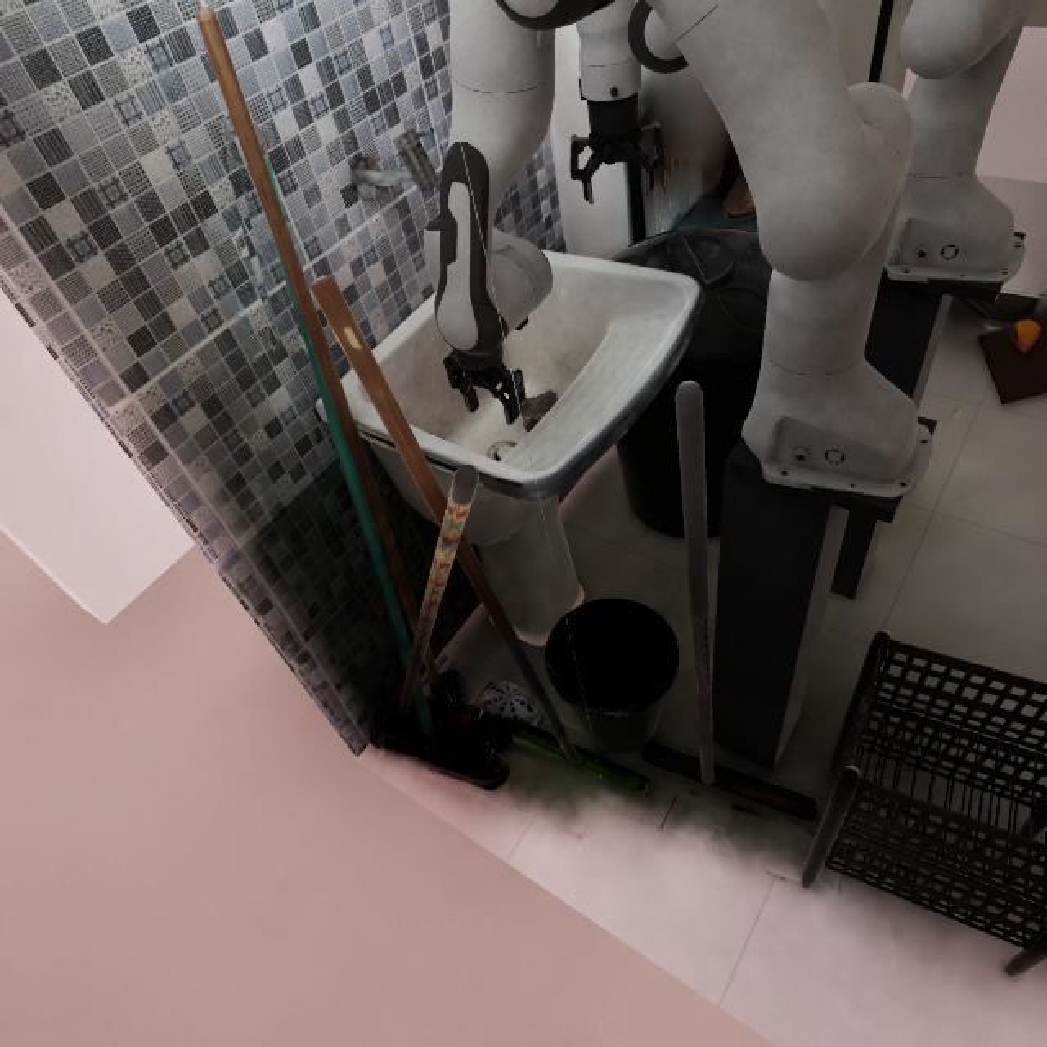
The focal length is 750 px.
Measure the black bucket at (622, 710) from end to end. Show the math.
Physical size ≈ 28.3 cm
Opposite edges: (576, 607), (657, 721)
Apparent size = √((657 - 576)² + (721 - 607)²) = 140 px
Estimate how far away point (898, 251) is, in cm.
114.5
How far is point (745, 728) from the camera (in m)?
1.46
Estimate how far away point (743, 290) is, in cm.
146.8
